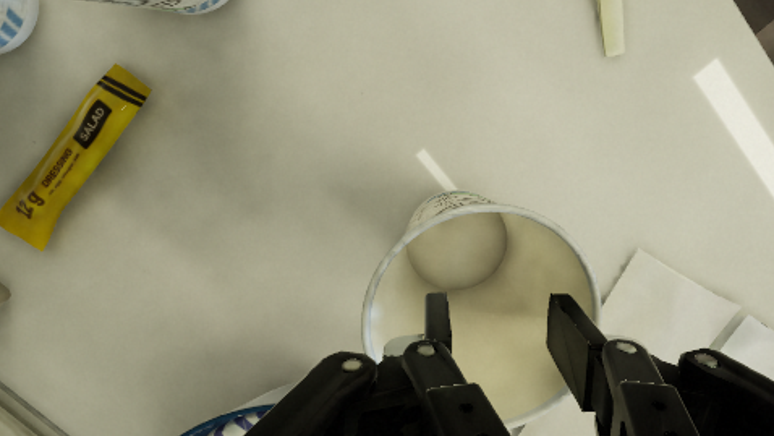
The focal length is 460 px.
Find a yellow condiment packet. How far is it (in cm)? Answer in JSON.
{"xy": [28, 211], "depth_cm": 24.4}
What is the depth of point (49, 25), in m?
0.237
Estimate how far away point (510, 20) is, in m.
0.256
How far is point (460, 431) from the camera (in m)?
0.082
